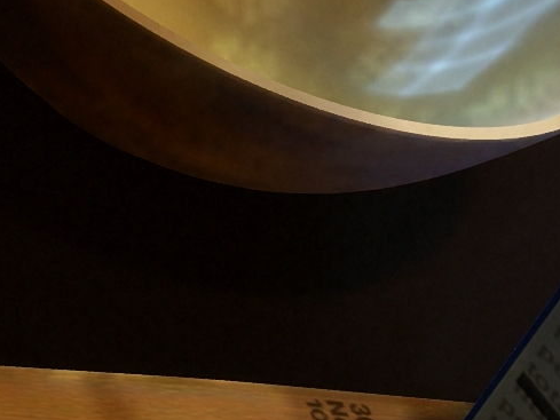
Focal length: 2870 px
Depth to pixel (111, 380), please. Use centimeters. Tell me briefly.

In this image, the depth of pixel (111, 380) is roughly 49.5 cm.

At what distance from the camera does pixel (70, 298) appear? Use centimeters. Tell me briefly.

In camera coordinates, pixel (70, 298) has a depth of 52.0 cm.

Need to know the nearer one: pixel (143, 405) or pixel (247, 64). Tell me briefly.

Comparing pixel (143, 405) with pixel (247, 64), the nearer to the camera is pixel (143, 405).

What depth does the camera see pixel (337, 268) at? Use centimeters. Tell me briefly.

Pixel (337, 268) lies at roughly 56.6 cm from the camera.

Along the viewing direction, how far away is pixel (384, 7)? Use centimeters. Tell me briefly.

From the viewpoint of this photo, pixel (384, 7) is 60.5 cm away.

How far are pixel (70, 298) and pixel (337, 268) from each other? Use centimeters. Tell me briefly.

As the crow flies, pixel (70, 298) to pixel (337, 268) is 6.8 cm.

